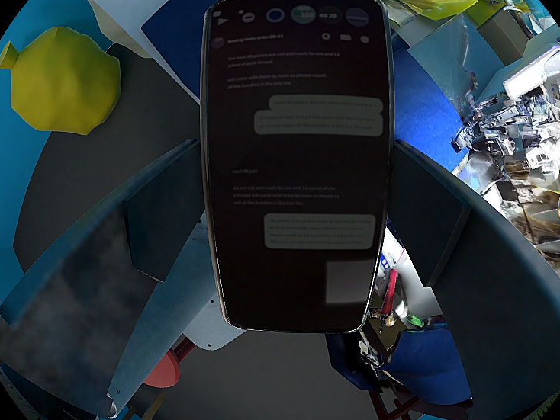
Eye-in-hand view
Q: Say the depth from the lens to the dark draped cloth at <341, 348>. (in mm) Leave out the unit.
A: 716
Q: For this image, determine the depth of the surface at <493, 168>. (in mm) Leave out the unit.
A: 127
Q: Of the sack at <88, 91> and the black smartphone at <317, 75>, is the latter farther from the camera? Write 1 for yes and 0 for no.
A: 0
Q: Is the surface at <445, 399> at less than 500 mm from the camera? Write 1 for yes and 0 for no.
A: 1
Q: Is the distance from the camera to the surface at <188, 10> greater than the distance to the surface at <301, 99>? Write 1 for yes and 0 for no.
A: 1
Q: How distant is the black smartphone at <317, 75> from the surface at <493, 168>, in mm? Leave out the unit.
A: 172
